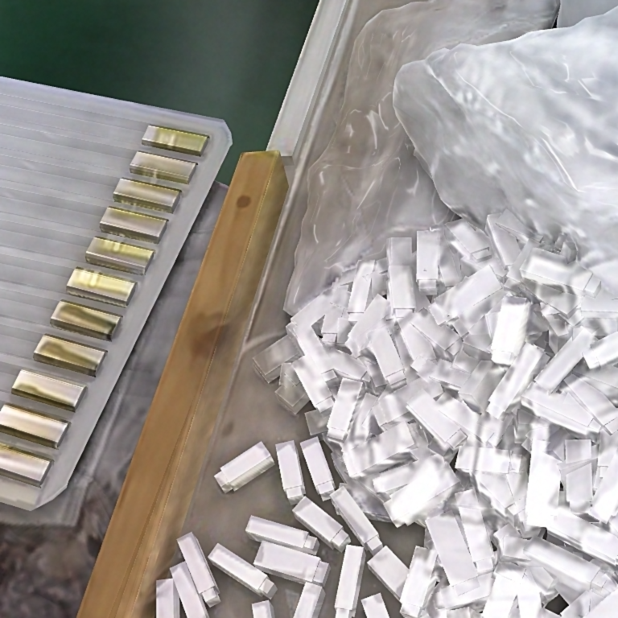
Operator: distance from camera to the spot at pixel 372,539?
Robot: 37 centimeters.
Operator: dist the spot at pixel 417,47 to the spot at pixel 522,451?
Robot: 21 centimeters.
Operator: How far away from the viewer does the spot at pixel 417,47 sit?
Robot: 48 centimeters.
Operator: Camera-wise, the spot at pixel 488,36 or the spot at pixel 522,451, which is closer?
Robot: The spot at pixel 522,451.
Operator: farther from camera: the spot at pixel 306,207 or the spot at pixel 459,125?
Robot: The spot at pixel 306,207.
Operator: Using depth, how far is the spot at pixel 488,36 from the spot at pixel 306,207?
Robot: 11 centimeters.
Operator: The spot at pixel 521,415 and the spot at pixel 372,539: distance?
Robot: 7 centimeters.
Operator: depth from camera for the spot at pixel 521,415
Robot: 35 centimeters.
